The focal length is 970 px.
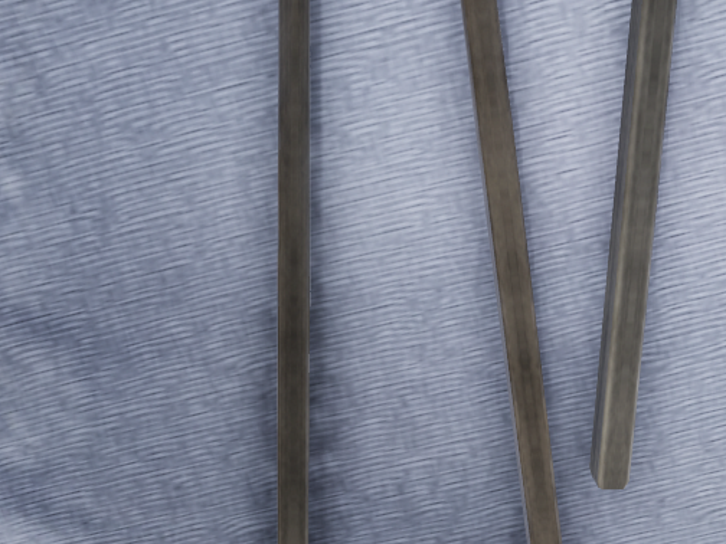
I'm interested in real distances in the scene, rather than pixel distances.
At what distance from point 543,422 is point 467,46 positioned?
0.237ft

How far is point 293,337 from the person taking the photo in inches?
7.05

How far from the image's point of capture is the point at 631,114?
0.170m

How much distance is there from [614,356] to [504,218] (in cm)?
3.4

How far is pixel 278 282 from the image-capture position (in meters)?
0.176

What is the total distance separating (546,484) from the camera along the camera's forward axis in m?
0.195

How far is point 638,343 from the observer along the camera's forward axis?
186 mm

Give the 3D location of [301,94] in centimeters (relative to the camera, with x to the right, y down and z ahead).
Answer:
(-1.0, -3.0, 16.3)

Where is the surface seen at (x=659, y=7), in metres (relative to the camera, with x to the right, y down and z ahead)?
(0.049, -0.044, 0.162)

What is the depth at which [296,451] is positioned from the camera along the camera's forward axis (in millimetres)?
188

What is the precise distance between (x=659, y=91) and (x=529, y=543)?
92 millimetres

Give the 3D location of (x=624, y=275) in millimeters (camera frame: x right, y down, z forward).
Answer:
(46, 0, 180)

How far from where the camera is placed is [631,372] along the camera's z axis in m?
0.188

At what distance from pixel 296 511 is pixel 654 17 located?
0.365 feet

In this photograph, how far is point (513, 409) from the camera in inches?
7.46

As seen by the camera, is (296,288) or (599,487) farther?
(599,487)

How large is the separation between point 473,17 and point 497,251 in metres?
0.042

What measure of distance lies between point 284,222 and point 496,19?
5.0 cm

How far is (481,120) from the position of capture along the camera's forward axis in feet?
0.547

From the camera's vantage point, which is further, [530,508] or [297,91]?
[530,508]

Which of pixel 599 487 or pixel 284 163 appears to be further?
pixel 599 487
